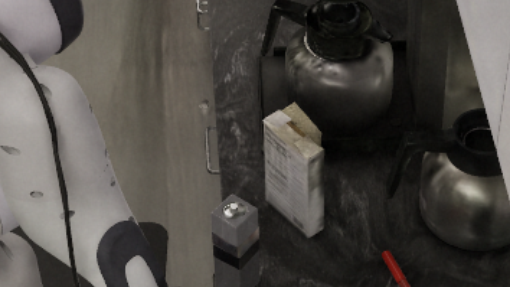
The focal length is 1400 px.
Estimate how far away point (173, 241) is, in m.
3.099
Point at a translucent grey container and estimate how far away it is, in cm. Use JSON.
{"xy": [228, 230], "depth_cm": 181.1}
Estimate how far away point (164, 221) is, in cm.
314.0
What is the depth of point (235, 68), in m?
2.237
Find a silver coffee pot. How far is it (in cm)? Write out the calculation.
Location: (356, 82)
Edge pixels: (285, 64), (393, 70)
Size in pixels = √((393 - 285)² + (70 - 64)²) = 108 px
Physical size ≈ 16.1 cm
Distance from the camera = focal length · physical size / size in pixels = 1400 · 16.1 / 108 = 208.7 cm
